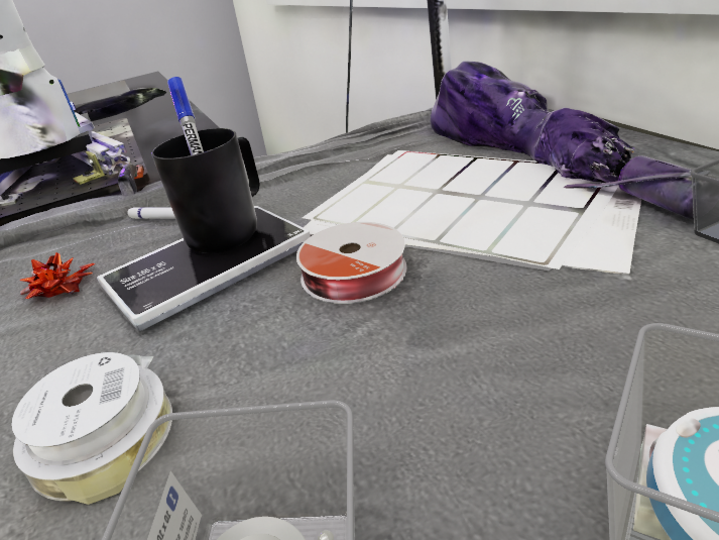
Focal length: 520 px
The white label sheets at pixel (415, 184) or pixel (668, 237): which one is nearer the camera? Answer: Pixel (668, 237)
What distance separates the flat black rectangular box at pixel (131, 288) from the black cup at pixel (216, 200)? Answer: 0.117 meters
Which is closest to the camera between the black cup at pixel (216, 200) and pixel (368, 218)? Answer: The black cup at pixel (216, 200)
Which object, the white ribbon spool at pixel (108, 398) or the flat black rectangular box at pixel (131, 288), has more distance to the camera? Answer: The flat black rectangular box
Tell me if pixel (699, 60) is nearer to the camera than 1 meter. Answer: Yes
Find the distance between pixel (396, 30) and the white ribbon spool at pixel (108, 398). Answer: 1.001 meters
